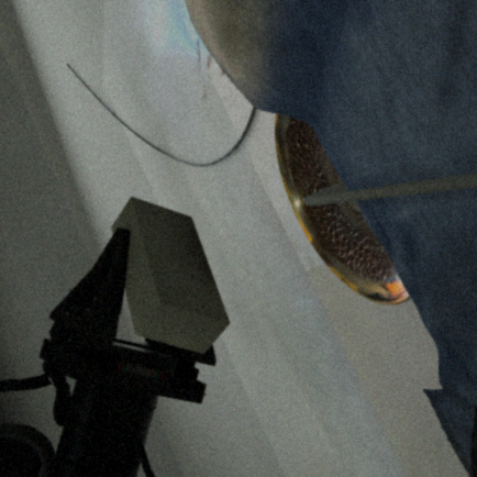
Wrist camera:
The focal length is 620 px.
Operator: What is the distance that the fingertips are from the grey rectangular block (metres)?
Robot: about 0.261 meters
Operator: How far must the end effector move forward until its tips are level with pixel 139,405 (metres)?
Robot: about 0.202 meters
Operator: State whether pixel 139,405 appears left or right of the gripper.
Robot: left
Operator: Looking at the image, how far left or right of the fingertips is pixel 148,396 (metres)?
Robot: 0.011 meters to the left
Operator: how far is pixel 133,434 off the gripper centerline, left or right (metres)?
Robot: 0.021 meters to the left
